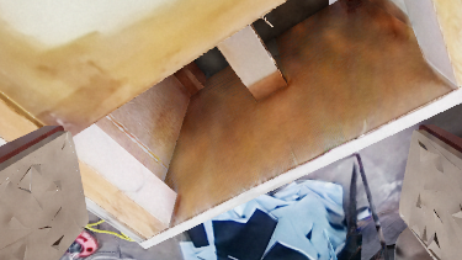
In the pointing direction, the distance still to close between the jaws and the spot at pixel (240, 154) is 11.5 in.
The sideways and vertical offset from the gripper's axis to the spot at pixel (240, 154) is 0.6 in to the left and 4.8 in down.
